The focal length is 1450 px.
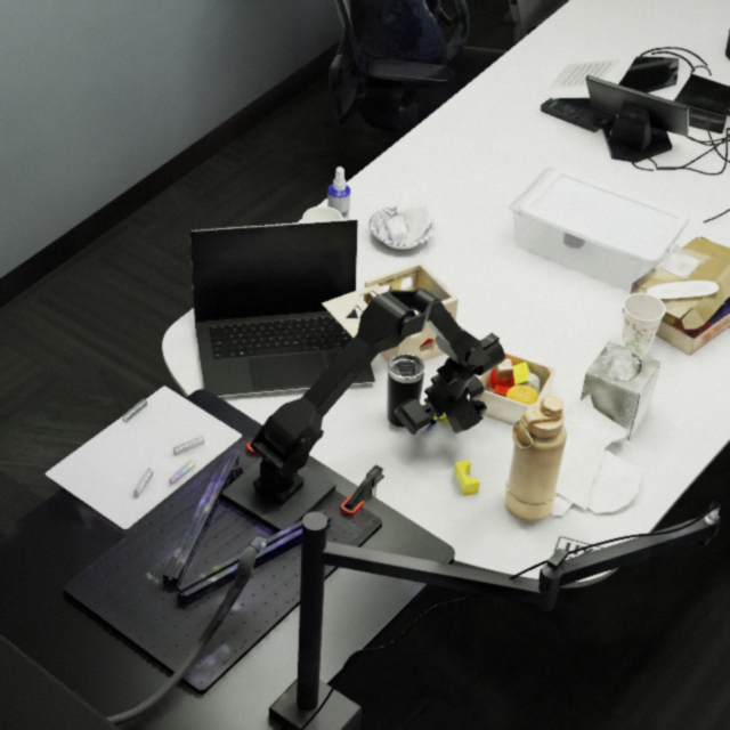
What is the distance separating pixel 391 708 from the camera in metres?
3.186

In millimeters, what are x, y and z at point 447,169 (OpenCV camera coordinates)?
(201, -476, 3517)

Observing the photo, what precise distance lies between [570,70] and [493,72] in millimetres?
213

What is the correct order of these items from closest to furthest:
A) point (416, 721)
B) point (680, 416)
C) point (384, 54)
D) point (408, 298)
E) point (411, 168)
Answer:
point (408, 298) < point (680, 416) < point (416, 721) < point (411, 168) < point (384, 54)

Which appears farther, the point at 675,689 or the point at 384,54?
the point at 384,54

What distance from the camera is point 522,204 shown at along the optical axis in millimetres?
3210

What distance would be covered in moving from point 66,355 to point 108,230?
57.0 centimetres

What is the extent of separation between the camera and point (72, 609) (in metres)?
2.301

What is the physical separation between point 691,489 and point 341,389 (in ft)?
5.257

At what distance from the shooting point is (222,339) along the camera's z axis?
2.993 m

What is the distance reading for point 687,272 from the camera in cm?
310.7

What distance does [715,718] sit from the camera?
126.38 inches

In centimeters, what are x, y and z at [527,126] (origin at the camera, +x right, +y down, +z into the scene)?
(41.3, -60.8, 367.8)

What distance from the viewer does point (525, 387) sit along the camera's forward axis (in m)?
2.873

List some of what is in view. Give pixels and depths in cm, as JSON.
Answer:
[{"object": "napkin", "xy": [411, 200], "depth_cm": 332.1}, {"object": "tissue", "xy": [616, 486], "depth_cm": 273.0}, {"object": "plastic bin", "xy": [599, 266], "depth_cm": 319.7}, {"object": "black screen", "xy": [631, 131], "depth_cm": 356.1}, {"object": "white board", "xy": [146, 443], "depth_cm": 257.3}]

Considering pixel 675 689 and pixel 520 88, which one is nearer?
pixel 675 689

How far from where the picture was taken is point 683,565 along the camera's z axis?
353.4 cm

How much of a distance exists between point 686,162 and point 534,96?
45.1 centimetres
